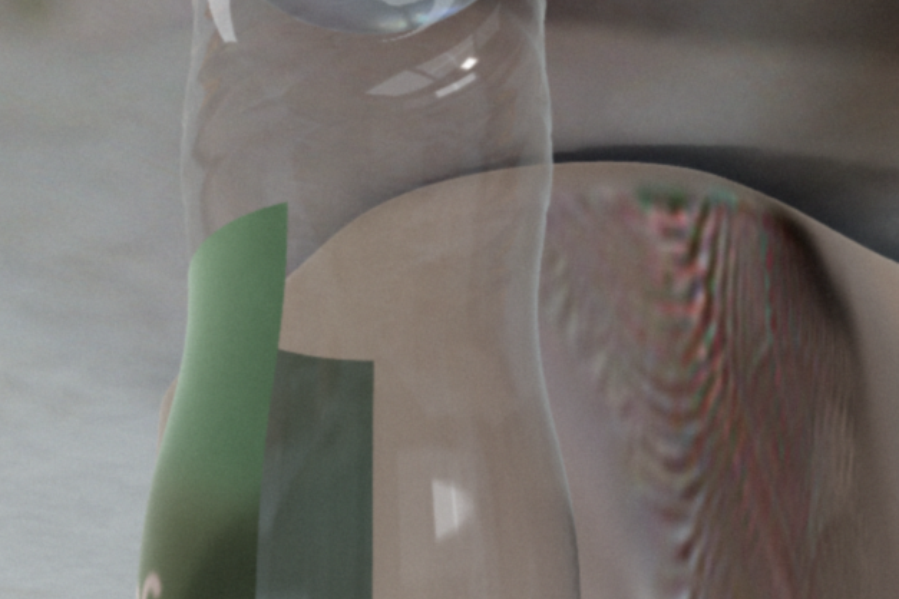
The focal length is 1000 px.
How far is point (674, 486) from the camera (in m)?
0.227
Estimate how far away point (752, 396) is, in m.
0.241
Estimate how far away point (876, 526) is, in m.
0.252
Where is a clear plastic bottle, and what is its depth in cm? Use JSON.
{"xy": [438, 552], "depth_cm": 11.6}
